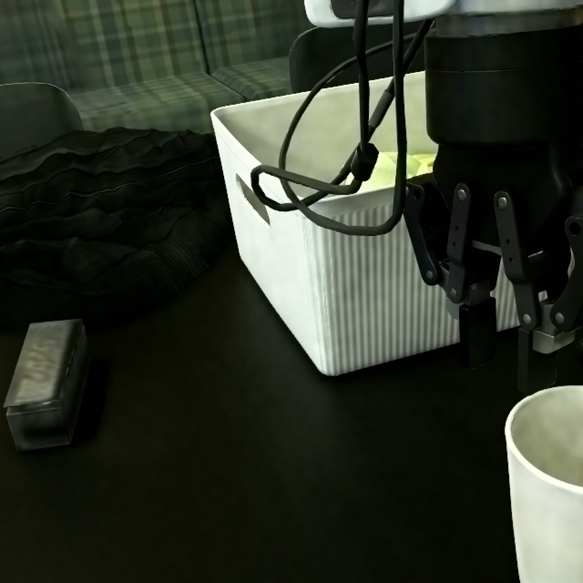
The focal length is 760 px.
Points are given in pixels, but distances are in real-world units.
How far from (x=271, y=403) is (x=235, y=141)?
0.232 meters

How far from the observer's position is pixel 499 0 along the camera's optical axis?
298mm

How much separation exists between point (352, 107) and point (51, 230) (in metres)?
0.372

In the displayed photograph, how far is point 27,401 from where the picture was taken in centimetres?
56.0

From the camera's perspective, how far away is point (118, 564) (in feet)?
1.549

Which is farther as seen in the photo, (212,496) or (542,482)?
(212,496)

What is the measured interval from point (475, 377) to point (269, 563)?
239 millimetres

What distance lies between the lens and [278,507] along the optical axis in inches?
19.78

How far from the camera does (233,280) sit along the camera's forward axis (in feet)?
2.637

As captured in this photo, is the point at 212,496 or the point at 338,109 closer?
the point at 212,496

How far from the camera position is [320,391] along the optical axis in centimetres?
61.3

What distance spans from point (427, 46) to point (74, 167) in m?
0.760

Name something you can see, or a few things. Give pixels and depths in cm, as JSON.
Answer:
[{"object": "small box", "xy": [42, 383], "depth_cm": 57.9}]

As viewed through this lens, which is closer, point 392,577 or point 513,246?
point 513,246

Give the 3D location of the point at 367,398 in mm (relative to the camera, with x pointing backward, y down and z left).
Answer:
(-599, 84, -60)

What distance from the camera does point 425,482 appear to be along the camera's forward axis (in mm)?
511

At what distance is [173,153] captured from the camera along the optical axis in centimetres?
104.9

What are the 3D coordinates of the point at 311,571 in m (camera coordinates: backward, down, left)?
(-0.453, 0.167, -0.012)
